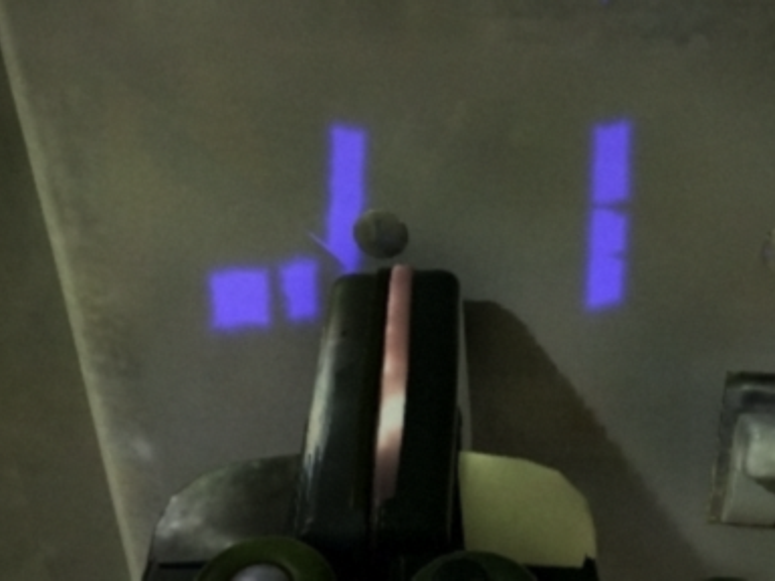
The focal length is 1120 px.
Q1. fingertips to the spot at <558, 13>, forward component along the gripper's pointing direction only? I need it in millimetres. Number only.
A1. 5

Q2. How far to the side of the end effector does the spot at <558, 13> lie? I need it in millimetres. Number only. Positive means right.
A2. 17

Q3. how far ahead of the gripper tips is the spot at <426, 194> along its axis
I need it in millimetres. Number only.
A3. 6

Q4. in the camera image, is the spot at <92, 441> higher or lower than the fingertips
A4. lower

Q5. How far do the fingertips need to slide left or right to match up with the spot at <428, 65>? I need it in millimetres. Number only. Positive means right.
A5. 4

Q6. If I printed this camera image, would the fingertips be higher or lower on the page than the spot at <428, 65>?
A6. lower

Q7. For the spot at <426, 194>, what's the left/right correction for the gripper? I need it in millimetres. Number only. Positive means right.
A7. 4

